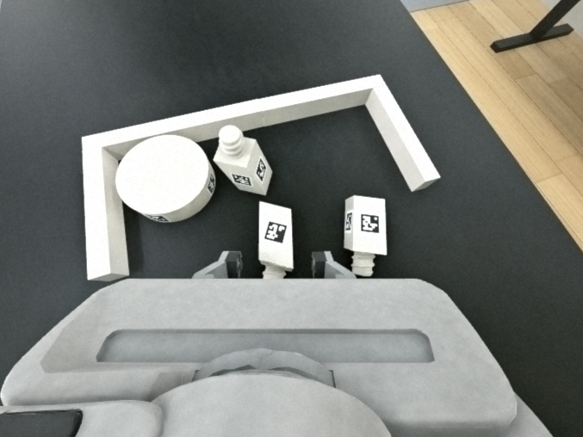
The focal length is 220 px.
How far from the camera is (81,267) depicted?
23.6cm

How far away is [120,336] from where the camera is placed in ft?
0.34

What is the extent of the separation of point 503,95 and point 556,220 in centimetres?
162.6

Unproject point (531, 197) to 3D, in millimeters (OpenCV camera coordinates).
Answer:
(313, -28, 297)

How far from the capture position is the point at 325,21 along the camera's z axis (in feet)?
1.26

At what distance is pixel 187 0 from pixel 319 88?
317 mm

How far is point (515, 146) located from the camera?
4.108 ft

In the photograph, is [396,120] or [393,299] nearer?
[393,299]

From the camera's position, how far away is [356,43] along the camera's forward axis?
1.217 ft

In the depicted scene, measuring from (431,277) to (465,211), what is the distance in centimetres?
10.2

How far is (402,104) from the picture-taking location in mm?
335

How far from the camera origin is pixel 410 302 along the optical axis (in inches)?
4.76

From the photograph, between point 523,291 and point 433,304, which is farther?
point 523,291

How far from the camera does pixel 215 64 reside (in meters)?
0.34

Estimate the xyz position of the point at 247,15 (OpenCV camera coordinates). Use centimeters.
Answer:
(-7.7, -35.3, 37.8)

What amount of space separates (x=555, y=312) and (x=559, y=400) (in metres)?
0.08

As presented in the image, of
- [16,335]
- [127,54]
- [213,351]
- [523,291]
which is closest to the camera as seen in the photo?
[213,351]

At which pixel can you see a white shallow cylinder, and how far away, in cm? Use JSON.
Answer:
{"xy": [173, 180], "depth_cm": 24.1}
